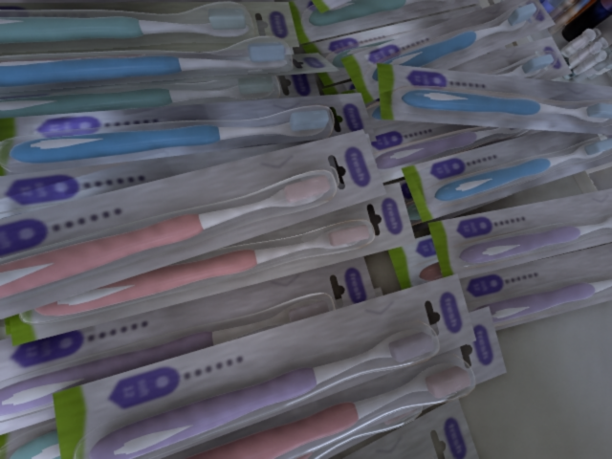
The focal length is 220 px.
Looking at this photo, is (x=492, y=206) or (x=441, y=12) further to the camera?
(x=441, y=12)

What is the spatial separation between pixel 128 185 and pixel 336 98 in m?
0.15

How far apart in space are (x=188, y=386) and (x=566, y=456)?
286mm

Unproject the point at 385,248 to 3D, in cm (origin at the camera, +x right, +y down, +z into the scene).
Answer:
(5.6, 1.3, 15.5)

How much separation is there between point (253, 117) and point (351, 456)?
0.23 metres

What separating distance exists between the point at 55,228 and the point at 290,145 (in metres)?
0.13

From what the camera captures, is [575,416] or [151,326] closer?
[151,326]

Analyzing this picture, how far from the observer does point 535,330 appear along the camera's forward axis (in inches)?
7.46

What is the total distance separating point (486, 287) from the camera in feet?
0.59

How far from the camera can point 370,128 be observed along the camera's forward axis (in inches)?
6.65

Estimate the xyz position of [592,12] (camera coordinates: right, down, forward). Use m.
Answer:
(1.447, -1.095, 1.124)

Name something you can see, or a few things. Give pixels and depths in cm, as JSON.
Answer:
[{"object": "pink toothbrush packet", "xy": [350, 227], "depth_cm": 13.4}, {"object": "purple toothbrush packet", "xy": [123, 426], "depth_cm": 10.3}]

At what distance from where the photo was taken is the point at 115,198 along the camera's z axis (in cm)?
11.5

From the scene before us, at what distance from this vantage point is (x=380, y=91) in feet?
0.55

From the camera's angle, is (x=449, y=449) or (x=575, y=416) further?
(x=575, y=416)

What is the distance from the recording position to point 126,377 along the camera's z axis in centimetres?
11.3

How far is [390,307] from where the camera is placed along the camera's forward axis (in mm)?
142

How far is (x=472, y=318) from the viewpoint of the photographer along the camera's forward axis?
6.02 inches
